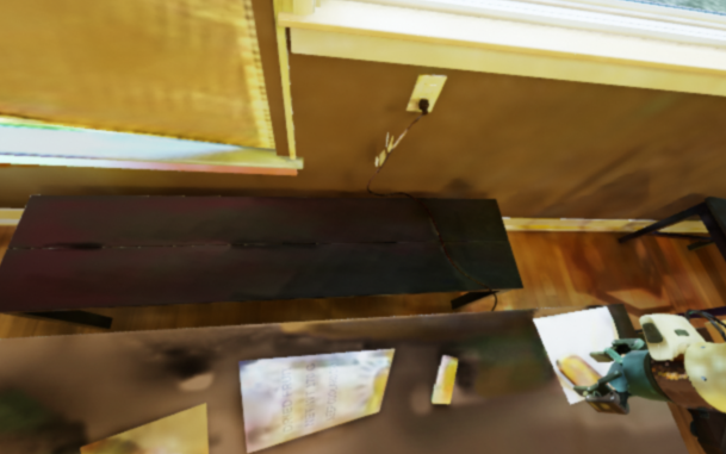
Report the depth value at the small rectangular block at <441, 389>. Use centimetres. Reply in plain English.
Measured from the camera, the small rectangular block at <441, 389> is 55.8 cm away.
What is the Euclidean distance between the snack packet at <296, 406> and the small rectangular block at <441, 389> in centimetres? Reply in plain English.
The direct distance between the snack packet at <296, 406> and the small rectangular block at <441, 389> works out to 27.0 cm.
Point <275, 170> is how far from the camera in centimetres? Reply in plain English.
Looking through the camera, point <275, 170> is about 104.6 cm away.
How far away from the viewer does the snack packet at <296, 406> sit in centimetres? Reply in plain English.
In camera coordinates, the snack packet at <296, 406> has a depth of 48.9 cm.
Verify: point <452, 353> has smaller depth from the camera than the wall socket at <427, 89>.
Yes
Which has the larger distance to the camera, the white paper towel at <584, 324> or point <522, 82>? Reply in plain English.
Between point <522, 82> and the white paper towel at <584, 324>, the one that lies farther from the camera is point <522, 82>.
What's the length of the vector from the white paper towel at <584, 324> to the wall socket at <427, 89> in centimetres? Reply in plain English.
Straight-line distance, the white paper towel at <584, 324> to the wall socket at <427, 89>: 67.8 cm.
